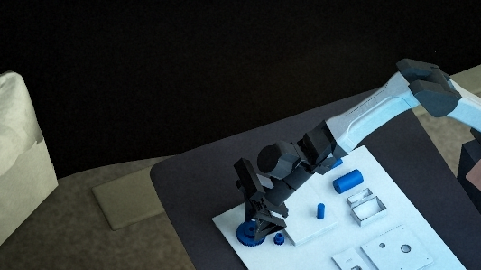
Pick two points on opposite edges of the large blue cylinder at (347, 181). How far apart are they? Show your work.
Actual span ≈ 6.6 cm
Edge pixels: (334, 188), (361, 174)
Apparent span = √((361 − 334)² + (188 − 174)²) = 30 px
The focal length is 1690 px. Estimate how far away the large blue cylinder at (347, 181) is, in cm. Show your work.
Distance = focal length × actual span ÷ apparent span = 1690 × 6.6 ÷ 30 = 371.8 cm
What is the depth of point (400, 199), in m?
3.59
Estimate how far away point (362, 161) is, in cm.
364.8
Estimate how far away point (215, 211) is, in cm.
356.6
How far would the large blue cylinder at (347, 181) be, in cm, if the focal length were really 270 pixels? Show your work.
Distance = focal length × actual span ÷ apparent span = 270 × 6.6 ÷ 30 = 59.4 cm
